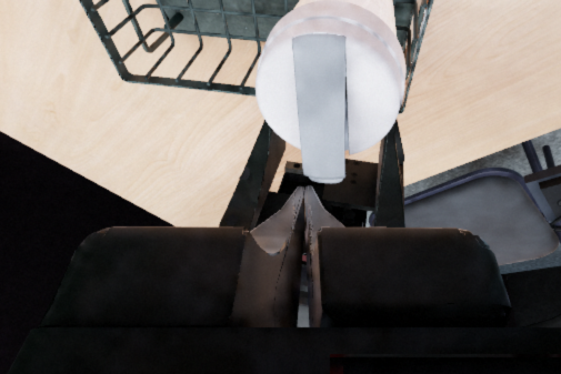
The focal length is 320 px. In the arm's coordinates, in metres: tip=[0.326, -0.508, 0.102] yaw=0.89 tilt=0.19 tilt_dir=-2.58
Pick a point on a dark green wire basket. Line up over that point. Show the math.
Dark green wire basket: at (183, 13)
Going straight down, the gripper lands at: (319, 125)
Error right in the picture ≈ -0.154 m
Error up in the picture ≈ -0.023 m (measured parallel to the ground, though from here the point appears above the landing spot)
Picture right, in the arm's axes = (cos(yaw), sin(yaw)) = (cos(0.89), sin(0.89)) = (0.629, 0.777)
Picture up, in the arm's axes = (-sin(yaw), cos(yaw)) = (-0.777, 0.629)
Move = error right × picture right + error up × picture up = -0.154 × (0.629, 0.777) + (-0.023) × (-0.777, 0.629) = (-0.079, -0.134) m
Target = tip + move = (0.326, -0.508) + (-0.079, -0.134) = (0.247, -0.642) m
Distance to move = √((-0.079)² + (-0.134)²) = 0.156 m
Lined up to begin with (within 0.02 m)? 0.156 ≥ 0.02, so no
